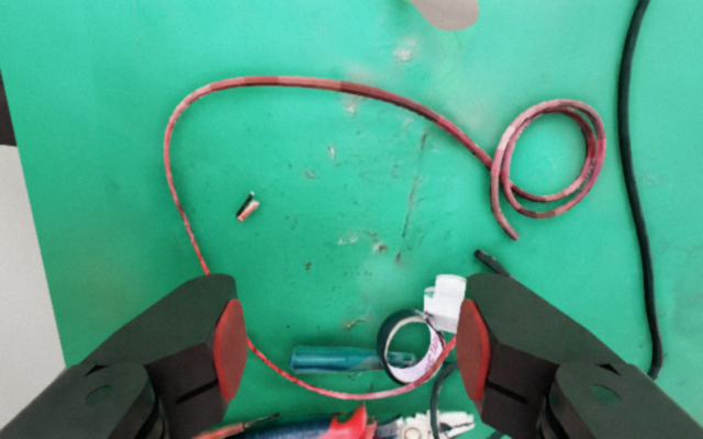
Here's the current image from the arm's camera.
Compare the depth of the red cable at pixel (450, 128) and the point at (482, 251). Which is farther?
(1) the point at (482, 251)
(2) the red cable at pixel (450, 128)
(1) the point at (482, 251)
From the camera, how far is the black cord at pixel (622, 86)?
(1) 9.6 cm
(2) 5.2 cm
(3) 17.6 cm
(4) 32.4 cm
(3) 17.6 cm
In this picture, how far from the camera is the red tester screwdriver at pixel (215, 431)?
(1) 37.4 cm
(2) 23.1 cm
(2) 23.1 cm
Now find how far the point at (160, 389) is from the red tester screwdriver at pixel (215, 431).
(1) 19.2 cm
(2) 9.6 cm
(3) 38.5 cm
(1) 19.2 cm
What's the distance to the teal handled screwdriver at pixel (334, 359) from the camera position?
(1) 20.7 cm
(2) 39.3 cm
(1) 20.7 cm
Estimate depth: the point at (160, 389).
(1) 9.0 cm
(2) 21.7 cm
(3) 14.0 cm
(1) 9.0 cm
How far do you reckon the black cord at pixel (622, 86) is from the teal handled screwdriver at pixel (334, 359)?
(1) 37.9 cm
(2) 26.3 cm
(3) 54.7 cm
(2) 26.3 cm
